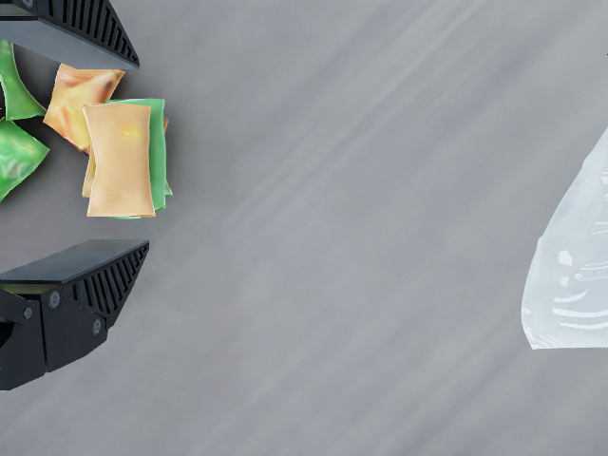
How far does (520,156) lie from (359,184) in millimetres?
119

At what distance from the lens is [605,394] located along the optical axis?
1.163ft

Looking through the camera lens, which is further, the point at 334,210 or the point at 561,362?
the point at 561,362

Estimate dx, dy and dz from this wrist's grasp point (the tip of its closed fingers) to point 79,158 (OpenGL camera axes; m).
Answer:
(-0.049, 0.008, -0.054)

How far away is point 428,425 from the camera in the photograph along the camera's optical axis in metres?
0.328

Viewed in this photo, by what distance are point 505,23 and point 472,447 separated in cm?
31.5

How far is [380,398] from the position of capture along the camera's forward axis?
316mm

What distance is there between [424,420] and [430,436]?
1.6cm

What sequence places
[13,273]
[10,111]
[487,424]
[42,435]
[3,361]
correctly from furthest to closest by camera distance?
[487,424] > [42,435] > [10,111] > [13,273] > [3,361]

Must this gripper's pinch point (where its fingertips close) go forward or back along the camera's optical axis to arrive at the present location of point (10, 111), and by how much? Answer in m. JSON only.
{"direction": "forward", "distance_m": 0.031}

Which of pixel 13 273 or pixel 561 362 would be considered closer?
pixel 13 273

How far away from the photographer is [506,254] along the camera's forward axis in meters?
0.314

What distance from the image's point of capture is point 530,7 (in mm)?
285

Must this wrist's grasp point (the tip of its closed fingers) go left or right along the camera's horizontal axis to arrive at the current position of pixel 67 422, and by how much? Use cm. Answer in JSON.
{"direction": "left", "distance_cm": 7.0}

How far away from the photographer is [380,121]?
279 mm

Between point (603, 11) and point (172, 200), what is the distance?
31.9 cm

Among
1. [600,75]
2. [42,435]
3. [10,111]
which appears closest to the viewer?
[10,111]

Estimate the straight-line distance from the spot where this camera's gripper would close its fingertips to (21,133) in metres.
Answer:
0.086

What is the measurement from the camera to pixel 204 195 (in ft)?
0.876

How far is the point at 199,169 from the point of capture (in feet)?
0.865

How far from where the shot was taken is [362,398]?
31.3cm

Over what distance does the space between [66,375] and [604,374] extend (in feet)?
1.331

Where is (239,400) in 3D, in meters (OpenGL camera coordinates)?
(-0.044, -0.119, -0.295)

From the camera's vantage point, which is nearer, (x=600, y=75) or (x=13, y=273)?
(x=13, y=273)

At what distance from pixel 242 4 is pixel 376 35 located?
84 millimetres

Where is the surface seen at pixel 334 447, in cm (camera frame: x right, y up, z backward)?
(2.3, -16.3, -31.6)

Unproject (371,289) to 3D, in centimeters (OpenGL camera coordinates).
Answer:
(4.8, -4.3, -29.9)
